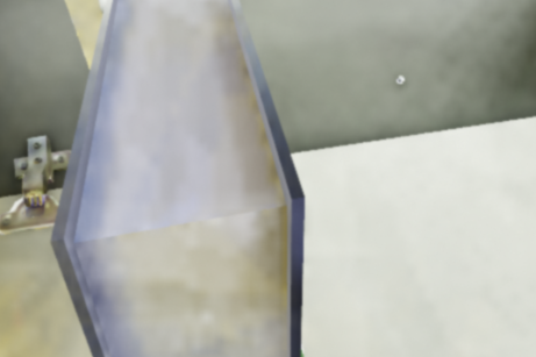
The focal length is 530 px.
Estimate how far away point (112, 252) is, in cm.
7.9
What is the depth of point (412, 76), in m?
0.542
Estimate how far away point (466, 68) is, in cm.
54.9
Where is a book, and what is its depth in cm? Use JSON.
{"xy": [176, 270], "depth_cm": 8.2}
